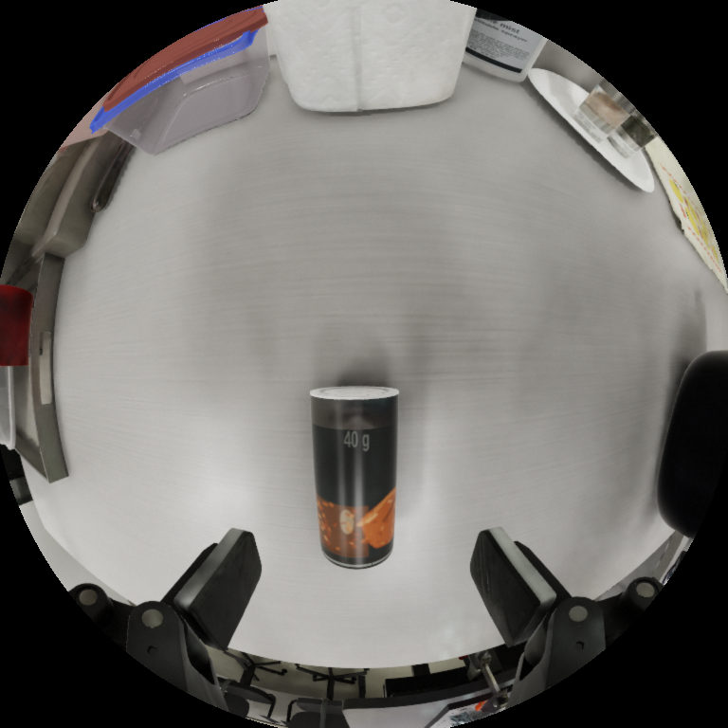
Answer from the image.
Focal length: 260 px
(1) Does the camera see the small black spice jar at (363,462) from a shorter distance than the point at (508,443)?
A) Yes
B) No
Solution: A
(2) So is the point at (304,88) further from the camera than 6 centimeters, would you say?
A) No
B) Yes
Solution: B
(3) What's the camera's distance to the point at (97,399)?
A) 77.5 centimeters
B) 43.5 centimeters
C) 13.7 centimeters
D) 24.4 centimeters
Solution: C
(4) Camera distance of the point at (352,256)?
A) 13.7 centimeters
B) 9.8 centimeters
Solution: A
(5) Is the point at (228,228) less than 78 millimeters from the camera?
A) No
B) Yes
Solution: A
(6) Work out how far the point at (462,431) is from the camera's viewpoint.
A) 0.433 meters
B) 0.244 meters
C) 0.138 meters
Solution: C
